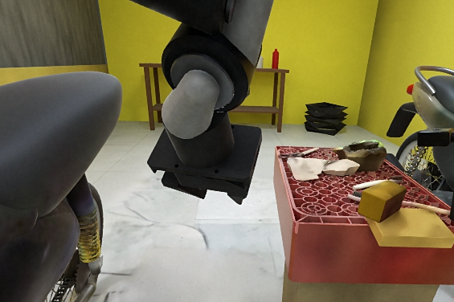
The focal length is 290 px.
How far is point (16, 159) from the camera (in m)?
0.428
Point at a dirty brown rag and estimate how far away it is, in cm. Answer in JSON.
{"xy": [374, 154], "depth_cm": 67.4}
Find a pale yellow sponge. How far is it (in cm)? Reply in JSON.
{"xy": [416, 233], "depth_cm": 41.8}
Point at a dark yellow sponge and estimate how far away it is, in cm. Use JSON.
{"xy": [378, 202], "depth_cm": 42.4}
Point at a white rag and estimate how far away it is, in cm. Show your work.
Location: (337, 166)
Opposite edges: (289, 169), (357, 169)
Size in pixels = 357 - 289 = 68 px
Physical size ≈ 15.8 cm
Depth = focal length * physical size / size in pixels = 290 * 15.8 / 68 = 67.4 cm
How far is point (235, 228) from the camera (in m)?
1.612
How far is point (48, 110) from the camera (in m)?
0.561
